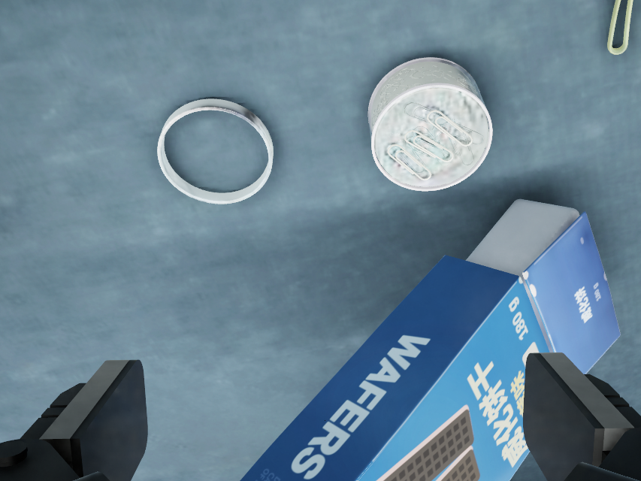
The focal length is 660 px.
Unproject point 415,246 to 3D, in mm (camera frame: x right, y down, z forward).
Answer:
(58, 4, 402)

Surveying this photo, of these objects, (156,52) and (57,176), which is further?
(57,176)

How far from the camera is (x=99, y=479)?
8.5cm

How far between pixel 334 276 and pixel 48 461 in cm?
32.3

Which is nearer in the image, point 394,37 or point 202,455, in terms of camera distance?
point 394,37

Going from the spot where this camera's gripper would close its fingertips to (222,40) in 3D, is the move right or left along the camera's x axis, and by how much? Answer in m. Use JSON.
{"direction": "left", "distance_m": 0.051}

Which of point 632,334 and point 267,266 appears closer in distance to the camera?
point 267,266

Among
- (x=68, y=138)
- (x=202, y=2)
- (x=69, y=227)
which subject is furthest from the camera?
(x=69, y=227)

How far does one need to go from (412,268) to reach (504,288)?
0.329 ft

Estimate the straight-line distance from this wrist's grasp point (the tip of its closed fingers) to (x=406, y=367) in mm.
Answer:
162

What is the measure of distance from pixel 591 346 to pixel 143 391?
0.971 feet

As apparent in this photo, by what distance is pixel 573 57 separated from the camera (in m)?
0.323

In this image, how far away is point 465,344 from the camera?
0.302 m

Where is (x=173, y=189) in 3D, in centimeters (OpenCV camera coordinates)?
(-8.3, -2.9, 37.5)

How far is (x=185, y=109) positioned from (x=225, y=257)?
0.106 metres

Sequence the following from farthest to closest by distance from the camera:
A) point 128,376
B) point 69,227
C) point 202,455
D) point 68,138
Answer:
point 202,455 → point 69,227 → point 68,138 → point 128,376

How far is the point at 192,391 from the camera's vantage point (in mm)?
493

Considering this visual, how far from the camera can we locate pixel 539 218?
353 millimetres

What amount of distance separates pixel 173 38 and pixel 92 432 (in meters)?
0.244

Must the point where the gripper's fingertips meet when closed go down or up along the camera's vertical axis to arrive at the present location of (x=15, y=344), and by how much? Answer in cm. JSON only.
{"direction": "down", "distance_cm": 3.8}

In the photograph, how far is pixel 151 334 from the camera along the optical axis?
0.452m

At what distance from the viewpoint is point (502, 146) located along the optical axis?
35.6 centimetres

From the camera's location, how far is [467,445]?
0.315 metres

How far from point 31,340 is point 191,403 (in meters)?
0.124

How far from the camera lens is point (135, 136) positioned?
1.156 feet

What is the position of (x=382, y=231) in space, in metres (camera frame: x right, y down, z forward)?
(0.038, -0.005, 0.395)

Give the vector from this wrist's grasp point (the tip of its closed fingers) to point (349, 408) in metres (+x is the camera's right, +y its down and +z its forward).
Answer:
(0.010, 0.044, 0.151)
